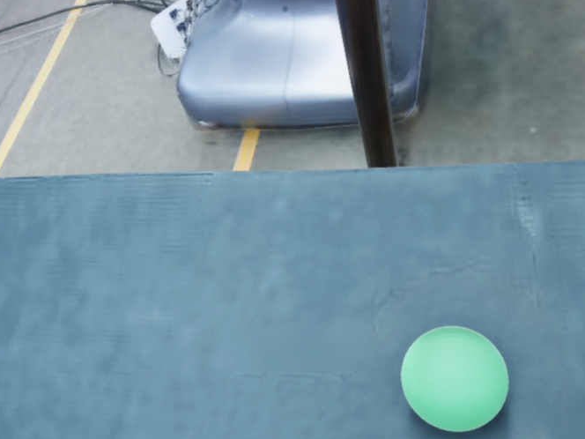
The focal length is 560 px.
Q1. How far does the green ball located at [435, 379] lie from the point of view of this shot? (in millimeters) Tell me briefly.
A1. Looks like 297 millimeters.

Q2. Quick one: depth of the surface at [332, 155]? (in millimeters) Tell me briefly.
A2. About 1428 millimeters.

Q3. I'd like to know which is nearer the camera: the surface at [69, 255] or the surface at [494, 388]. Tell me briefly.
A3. the surface at [494, 388]

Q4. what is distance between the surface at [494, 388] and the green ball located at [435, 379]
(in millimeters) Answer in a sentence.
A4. It comes to 31 millimeters.

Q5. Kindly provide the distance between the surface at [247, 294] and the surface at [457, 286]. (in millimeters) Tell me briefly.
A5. Looks like 150 millimeters.

